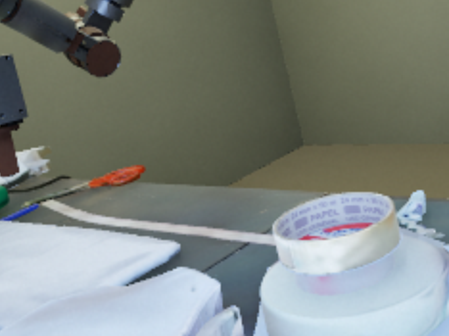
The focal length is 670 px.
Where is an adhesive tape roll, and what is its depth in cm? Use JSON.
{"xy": [284, 233], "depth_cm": 45.8}
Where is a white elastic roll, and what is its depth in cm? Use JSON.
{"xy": [394, 325], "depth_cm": 39.0}
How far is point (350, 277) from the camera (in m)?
0.414
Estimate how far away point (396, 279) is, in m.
0.422
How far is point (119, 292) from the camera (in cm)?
46.7
